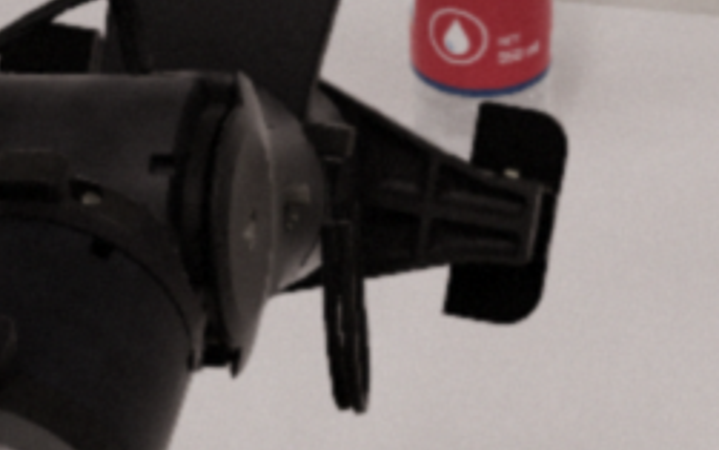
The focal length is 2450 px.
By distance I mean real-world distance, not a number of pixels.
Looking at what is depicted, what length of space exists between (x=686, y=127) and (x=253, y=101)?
2.084 feet

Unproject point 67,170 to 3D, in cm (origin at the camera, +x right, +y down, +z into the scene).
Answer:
(-5.2, -1.0, 44.4)

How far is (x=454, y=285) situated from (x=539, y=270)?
0.074 feet

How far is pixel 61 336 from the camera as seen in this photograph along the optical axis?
1.364 feet

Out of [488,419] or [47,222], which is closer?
[47,222]

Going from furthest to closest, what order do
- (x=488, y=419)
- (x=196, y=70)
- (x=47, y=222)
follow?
(x=488, y=419)
(x=196, y=70)
(x=47, y=222)

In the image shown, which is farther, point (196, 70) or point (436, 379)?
point (436, 379)

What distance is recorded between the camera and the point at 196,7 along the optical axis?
569 mm

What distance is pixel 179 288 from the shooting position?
1.465 ft

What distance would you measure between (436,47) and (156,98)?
0.593 metres

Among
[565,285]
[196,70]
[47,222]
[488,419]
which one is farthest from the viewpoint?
[565,285]

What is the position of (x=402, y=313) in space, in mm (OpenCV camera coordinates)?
(17, 36, 990)

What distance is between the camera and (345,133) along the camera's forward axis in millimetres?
565

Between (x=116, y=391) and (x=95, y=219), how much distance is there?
0.124 feet

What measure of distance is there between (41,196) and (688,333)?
56.6cm

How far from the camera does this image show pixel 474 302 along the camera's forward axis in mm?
631

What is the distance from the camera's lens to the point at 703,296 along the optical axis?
99.4 cm

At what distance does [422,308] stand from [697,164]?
0.517 feet

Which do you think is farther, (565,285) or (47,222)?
(565,285)

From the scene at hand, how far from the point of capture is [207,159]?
0.460 metres

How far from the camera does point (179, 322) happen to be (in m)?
0.443

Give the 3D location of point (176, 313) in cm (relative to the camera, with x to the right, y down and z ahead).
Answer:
(-3.3, 1.6, 44.3)

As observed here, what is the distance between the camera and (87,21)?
1.185m
